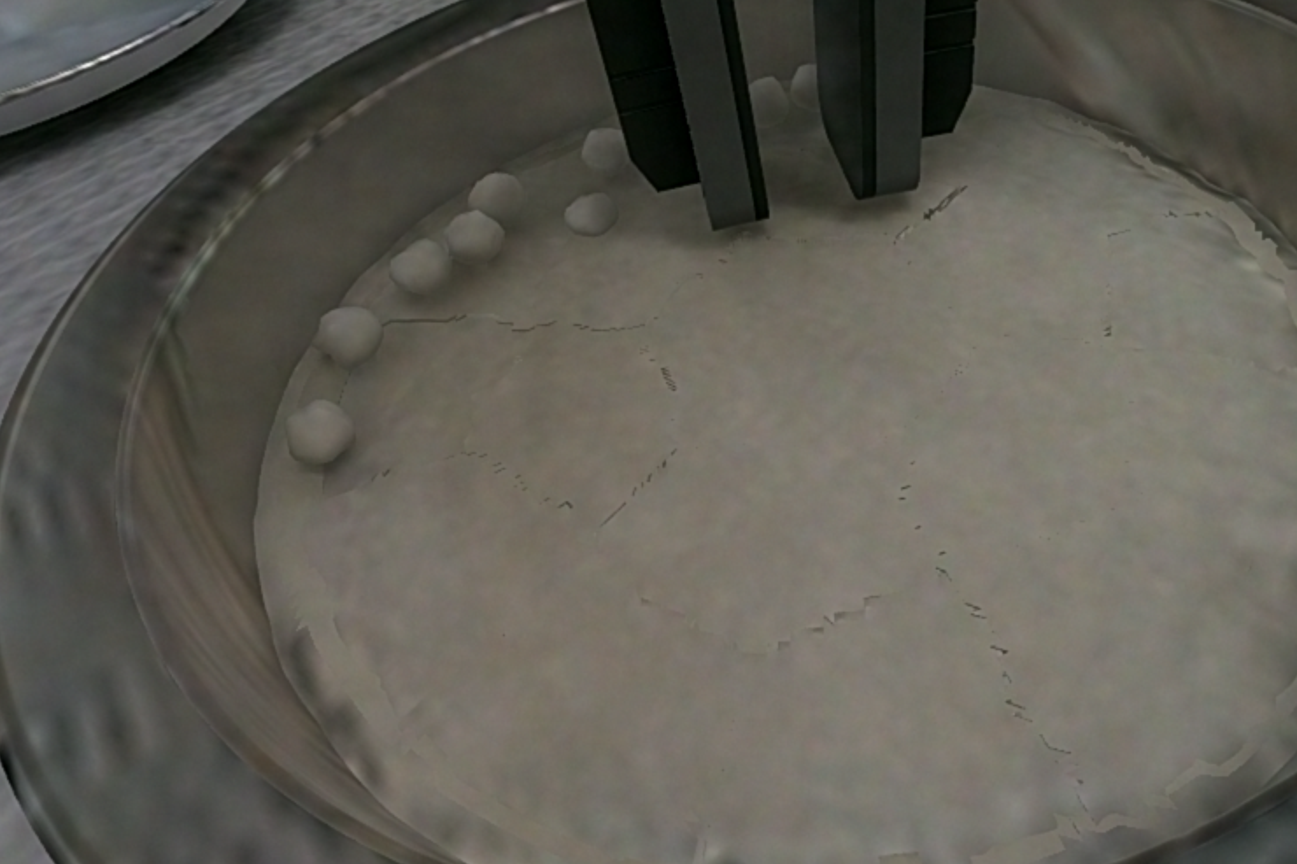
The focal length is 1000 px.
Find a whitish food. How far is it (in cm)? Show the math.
Location: (749, 319)
Edges: (639, 346), (981, 341)
Apparent size = √((981 - 639)² + (346 - 341)²) = 342 px
True size ≈ 3.4 cm
Depth = focal length × true size / apparent size = 1000 × 3.4 / 342 = 9.9 cm
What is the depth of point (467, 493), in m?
0.09
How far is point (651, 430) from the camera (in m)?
0.10
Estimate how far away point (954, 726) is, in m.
0.07
